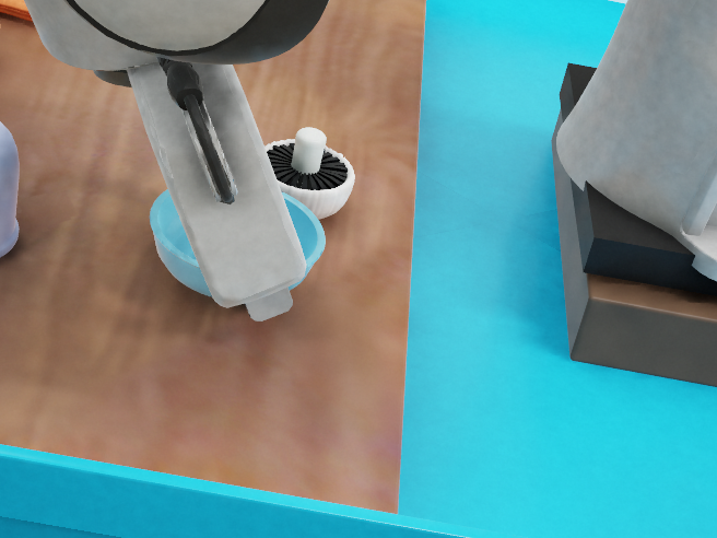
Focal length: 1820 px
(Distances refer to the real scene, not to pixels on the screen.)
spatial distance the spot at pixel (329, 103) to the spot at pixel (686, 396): 23.0 centimeters.
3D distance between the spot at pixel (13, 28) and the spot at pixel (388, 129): 19.4 centimeters.
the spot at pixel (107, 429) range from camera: 66.8 centimeters.
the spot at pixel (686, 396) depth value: 82.5 centimeters.
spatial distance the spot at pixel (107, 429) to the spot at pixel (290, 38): 20.8 centimeters.
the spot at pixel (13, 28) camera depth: 90.6 centimeters.
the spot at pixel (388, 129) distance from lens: 89.4 centimeters.
